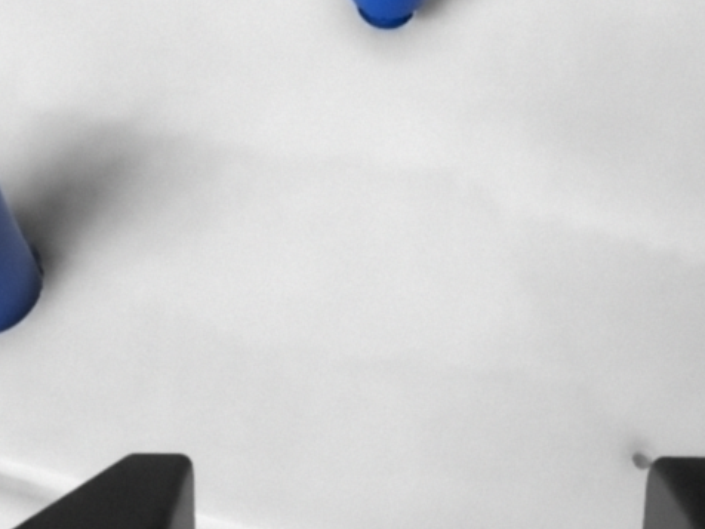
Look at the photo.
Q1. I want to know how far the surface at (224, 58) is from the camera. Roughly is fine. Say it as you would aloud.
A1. twenty-five centimetres

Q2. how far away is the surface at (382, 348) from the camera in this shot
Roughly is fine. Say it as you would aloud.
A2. twenty-four centimetres

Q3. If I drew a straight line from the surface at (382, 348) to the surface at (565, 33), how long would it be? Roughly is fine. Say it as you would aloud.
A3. six centimetres

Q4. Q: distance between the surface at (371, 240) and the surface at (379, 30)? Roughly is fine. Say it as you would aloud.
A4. three centimetres

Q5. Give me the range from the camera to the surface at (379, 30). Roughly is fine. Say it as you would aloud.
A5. twenty-six centimetres

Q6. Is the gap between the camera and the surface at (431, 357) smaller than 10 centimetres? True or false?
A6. false

